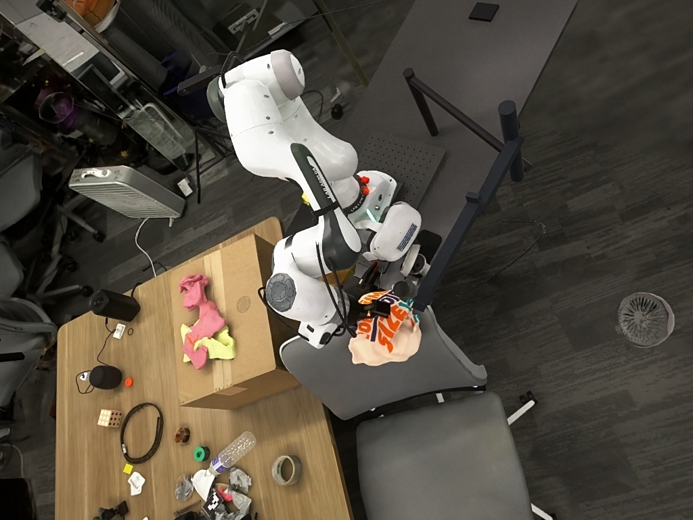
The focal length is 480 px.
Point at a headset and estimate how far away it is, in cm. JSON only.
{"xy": [407, 225], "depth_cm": 134.6}
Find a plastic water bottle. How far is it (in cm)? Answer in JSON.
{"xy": [218, 462], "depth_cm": 157.9}
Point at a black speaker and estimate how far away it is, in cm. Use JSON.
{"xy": [120, 309], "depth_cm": 196.3}
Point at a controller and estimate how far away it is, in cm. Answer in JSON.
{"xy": [415, 264], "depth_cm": 143.7}
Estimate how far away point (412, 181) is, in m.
1.614
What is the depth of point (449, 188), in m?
1.565
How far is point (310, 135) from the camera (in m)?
1.220
